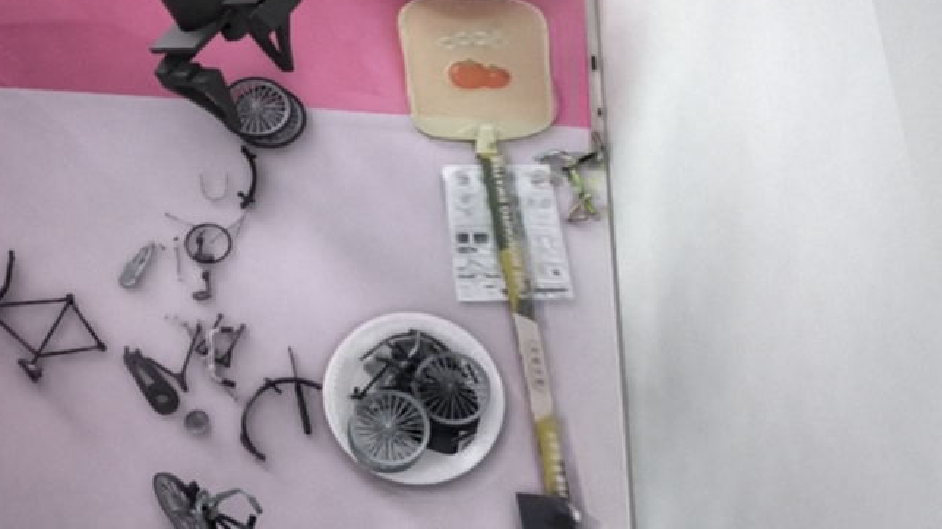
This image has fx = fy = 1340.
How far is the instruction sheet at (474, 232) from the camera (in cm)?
121.8
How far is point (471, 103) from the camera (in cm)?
127.6
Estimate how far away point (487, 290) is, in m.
1.160
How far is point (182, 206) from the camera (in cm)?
117.4
